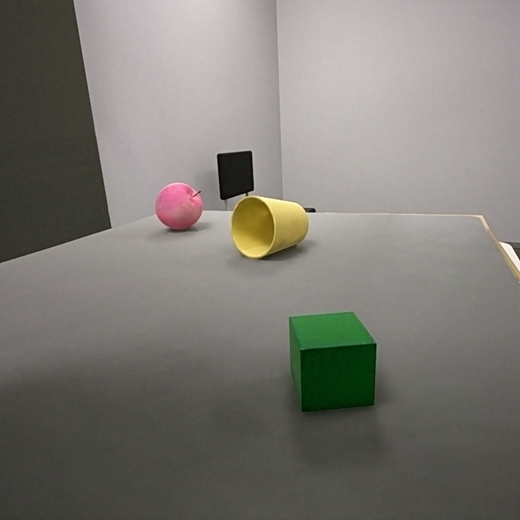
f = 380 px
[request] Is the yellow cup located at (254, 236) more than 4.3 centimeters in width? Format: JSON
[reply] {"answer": true}
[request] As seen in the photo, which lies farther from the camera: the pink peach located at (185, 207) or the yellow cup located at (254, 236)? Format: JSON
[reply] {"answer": "pink peach"}
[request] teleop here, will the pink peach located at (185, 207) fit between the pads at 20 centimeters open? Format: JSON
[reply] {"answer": true}
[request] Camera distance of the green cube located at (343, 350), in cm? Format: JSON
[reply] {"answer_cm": 19.4}
